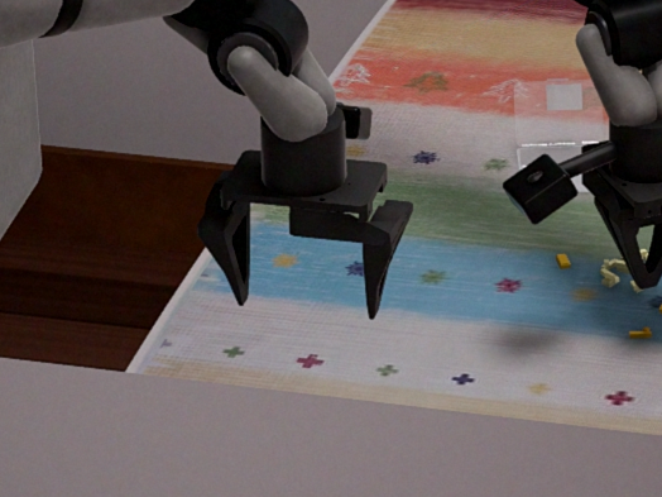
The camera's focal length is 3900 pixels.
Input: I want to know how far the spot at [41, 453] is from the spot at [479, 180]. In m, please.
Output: 1.94 m
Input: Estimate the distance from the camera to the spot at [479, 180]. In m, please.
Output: 3.18 m
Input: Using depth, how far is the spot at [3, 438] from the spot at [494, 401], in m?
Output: 1.63 m
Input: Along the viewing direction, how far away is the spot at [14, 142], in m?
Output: 2.90 m
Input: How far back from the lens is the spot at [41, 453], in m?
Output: 1.25 m
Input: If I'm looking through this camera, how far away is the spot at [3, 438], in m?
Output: 1.25 m
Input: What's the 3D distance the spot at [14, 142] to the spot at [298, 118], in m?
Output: 0.38 m
